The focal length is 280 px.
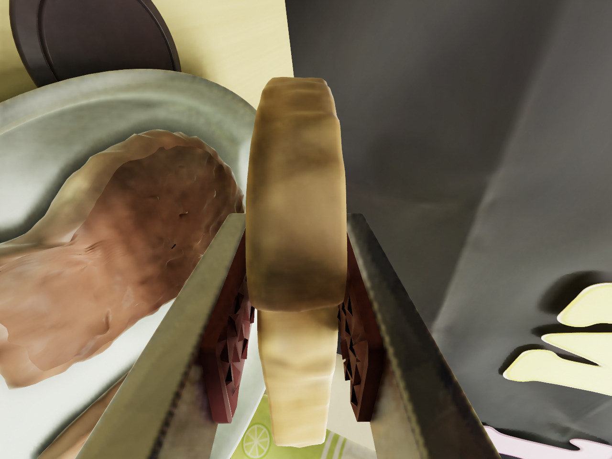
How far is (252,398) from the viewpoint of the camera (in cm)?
19.6

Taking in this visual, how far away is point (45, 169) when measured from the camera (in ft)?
0.271

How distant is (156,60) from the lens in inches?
4.44

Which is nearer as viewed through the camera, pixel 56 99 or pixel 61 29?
pixel 56 99

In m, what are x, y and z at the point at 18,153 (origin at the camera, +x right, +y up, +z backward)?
(-0.077, 0.020, -0.075)

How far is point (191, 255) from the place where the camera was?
0.419ft

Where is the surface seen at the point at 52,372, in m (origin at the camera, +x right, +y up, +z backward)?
(-0.076, -0.043, -0.083)

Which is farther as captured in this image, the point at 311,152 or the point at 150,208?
the point at 150,208

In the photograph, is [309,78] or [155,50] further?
[155,50]

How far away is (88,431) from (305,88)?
13.7 cm

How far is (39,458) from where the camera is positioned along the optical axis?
0.309 feet

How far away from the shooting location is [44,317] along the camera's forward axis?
0.077 m

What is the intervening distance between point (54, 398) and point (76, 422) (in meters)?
0.014

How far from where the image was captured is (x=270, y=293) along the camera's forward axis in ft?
0.153

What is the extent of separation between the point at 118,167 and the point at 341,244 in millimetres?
82

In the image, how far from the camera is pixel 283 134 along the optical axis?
0.051m

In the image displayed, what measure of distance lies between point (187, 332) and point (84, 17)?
0.110m
